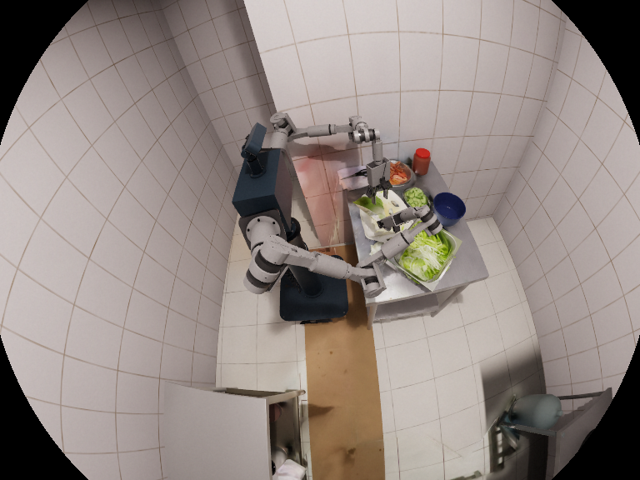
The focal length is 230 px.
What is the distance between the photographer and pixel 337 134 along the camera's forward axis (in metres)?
1.26

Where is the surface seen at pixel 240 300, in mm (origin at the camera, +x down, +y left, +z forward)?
(578, 761, 2060)

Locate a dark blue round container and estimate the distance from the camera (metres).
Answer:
[449, 211], 1.190 metres

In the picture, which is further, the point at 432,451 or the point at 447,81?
the point at 432,451

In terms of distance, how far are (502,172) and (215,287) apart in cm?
286.5

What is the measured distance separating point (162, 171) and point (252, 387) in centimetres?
186.1

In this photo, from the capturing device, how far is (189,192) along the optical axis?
1741 mm

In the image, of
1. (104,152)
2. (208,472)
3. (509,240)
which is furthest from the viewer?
(509,240)

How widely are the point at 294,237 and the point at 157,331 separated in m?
1.13

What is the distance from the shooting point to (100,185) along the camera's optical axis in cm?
83.0

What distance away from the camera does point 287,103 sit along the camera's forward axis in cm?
106.6

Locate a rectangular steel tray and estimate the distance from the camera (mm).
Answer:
(441,237), 1055 mm

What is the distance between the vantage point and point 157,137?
4.291 feet

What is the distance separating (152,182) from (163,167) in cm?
19.0

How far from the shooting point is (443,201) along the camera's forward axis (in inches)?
46.92

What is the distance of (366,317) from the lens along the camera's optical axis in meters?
1.80

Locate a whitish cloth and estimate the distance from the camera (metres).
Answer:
(358, 183), 1.408 metres

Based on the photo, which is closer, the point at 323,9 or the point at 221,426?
the point at 323,9

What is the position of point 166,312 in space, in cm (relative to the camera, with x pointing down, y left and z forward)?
(50.4, 106.3, 128.8)

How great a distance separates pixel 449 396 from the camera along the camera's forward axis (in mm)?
1305
